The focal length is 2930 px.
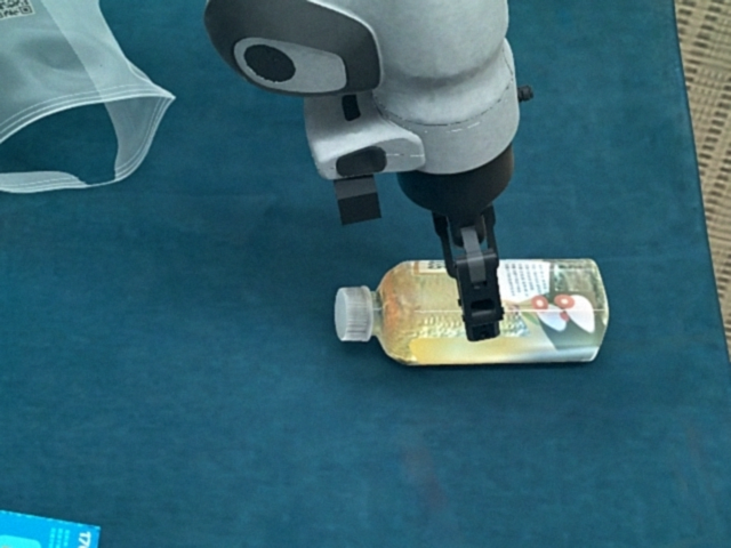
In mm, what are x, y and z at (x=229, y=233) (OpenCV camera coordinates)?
(-94, -28, 2023)

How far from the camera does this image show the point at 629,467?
1.95 m

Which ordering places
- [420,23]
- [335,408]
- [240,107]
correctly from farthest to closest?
[240,107] → [335,408] → [420,23]

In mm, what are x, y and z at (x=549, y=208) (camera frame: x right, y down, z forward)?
(132, -47, 2093)

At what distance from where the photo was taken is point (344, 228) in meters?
2.04

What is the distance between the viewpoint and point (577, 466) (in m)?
1.94

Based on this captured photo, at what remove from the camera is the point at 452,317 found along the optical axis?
1.94 m

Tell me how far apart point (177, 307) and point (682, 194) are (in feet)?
1.30

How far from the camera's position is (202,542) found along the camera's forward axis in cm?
184.8

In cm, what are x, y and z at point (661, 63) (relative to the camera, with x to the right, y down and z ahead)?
(22.4, -15.9, 221.4)

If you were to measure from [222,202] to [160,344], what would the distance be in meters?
0.14

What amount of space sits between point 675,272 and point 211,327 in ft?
1.12

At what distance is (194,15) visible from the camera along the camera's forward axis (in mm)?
2159

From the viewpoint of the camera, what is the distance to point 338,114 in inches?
70.68

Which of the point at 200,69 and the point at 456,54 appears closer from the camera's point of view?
the point at 456,54

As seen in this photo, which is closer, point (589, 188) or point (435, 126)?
point (435, 126)

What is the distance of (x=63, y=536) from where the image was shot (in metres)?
1.78

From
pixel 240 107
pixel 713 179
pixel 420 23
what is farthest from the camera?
pixel 713 179

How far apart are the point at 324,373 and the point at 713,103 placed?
792 mm

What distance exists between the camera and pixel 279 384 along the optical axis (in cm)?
194.3

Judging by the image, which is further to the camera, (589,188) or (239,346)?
(589,188)

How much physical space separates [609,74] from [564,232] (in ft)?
0.56

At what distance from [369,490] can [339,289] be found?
142mm
